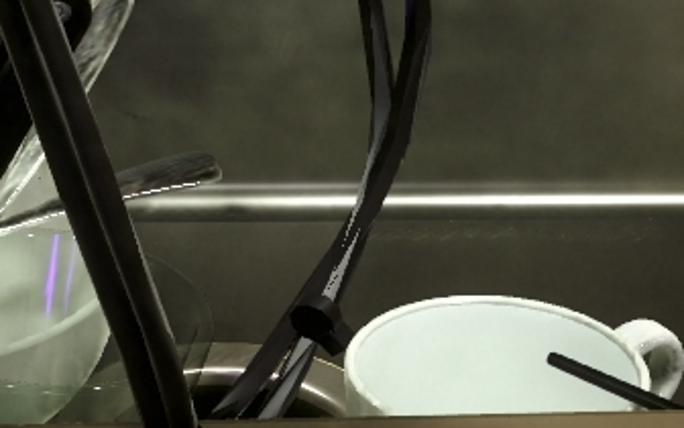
**Question:** Tell me the distance between the utensil at (650, 400) and the spoon at (198, 162). Round it.
**Answer:** 18 cm

**Question:** Which is at a greater distance from the camera, the spoon at (198, 162) or the spot at pixel (324, 286)?
**Answer:** The spoon at (198, 162)

**Question:** Looking at this photo, what's the depth of the utensil at (650, 400)? Round it.
**Answer:** 73 cm

